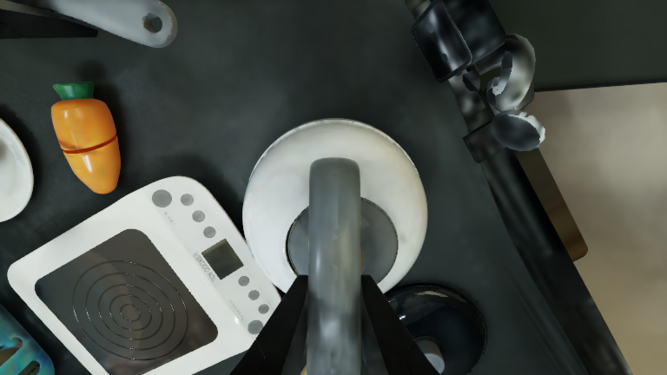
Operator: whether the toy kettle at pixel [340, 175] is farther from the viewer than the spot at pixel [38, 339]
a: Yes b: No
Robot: b
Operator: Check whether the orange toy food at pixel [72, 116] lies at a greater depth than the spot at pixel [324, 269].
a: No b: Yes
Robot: b
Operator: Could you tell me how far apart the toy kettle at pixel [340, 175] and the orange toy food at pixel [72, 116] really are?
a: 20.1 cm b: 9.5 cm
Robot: a
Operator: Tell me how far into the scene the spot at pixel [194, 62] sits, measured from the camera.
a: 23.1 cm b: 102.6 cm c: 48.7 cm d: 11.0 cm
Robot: a
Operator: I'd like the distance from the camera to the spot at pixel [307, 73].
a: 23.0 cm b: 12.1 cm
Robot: a
